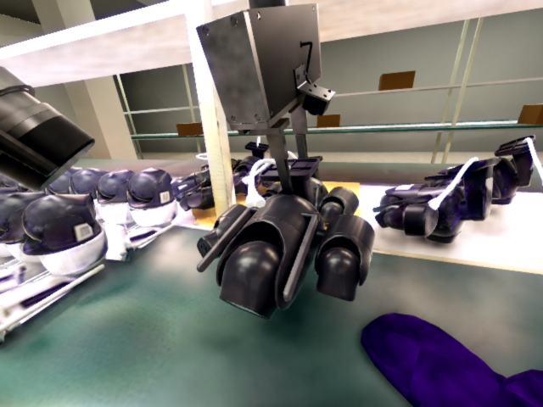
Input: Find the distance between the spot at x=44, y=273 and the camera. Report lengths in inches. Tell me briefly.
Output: Estimated at 15.0 inches.
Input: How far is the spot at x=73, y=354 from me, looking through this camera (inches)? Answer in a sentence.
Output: I'd estimate 10.3 inches.
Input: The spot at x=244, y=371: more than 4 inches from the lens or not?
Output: yep
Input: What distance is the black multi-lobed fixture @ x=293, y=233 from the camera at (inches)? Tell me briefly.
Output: 9.4 inches, roughly.
